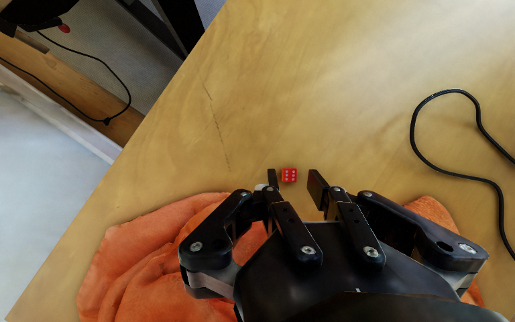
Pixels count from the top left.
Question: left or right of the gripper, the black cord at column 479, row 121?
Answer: Right

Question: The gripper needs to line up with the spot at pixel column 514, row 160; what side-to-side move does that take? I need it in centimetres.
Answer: 26.0 centimetres to the right

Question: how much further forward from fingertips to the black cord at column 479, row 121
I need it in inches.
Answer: 1.8 inches

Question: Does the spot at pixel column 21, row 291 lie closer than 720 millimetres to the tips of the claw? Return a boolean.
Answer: True

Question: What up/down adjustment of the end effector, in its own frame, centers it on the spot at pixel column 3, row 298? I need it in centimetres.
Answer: 19.8 centimetres down

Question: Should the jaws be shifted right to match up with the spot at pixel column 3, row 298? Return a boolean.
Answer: False

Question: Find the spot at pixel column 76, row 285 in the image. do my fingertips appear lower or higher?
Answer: Higher

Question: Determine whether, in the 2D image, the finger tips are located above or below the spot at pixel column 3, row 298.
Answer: Above

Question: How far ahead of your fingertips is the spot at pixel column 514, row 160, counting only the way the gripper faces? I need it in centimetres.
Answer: 3.0 centimetres

